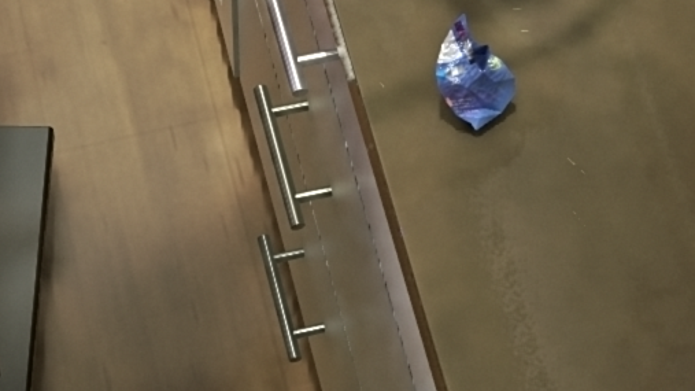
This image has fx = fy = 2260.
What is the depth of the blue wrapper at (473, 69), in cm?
141.2
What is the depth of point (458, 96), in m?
1.417
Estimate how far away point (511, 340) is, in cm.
137.2
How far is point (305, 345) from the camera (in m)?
2.323
